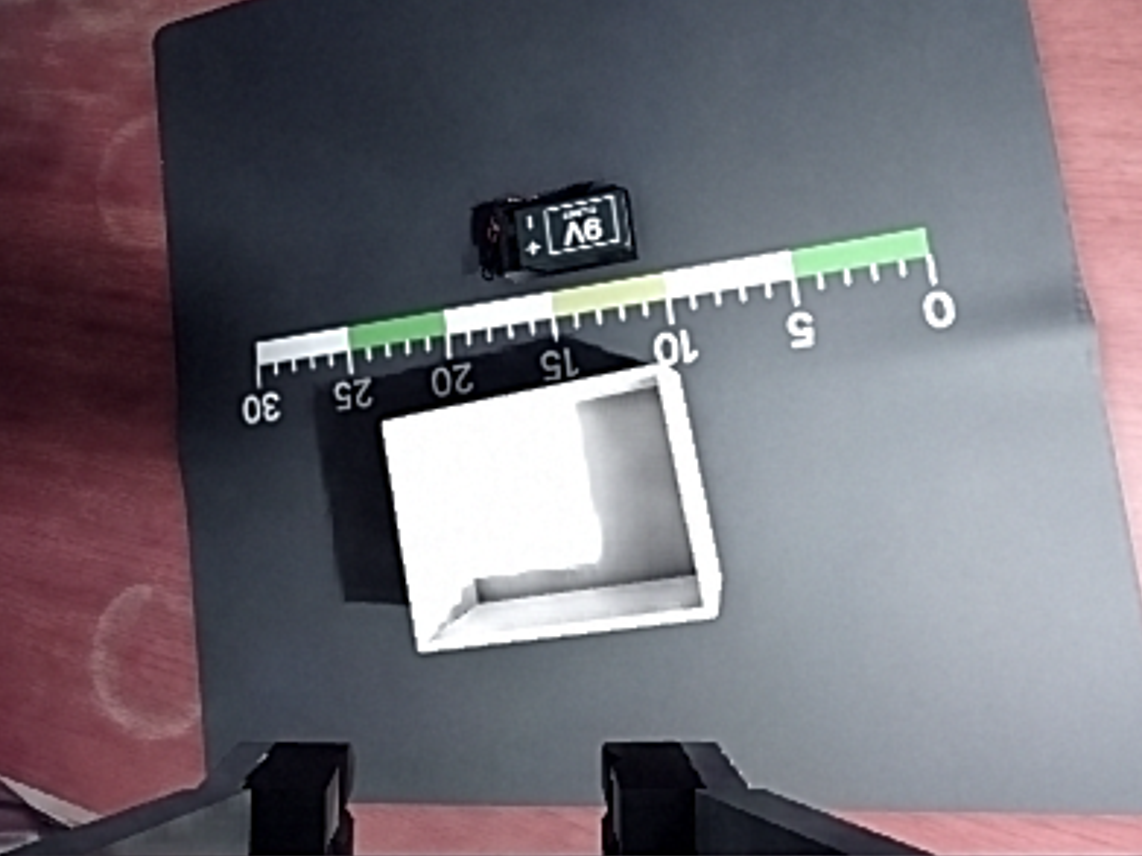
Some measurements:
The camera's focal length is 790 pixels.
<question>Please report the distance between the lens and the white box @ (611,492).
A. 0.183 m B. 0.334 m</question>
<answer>B</answer>
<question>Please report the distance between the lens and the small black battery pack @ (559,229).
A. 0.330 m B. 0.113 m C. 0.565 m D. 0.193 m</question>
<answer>A</answer>
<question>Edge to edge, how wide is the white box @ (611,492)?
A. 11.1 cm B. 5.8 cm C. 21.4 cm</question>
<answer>A</answer>
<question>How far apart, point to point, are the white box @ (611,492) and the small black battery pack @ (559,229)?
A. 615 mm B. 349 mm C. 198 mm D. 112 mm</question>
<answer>D</answer>
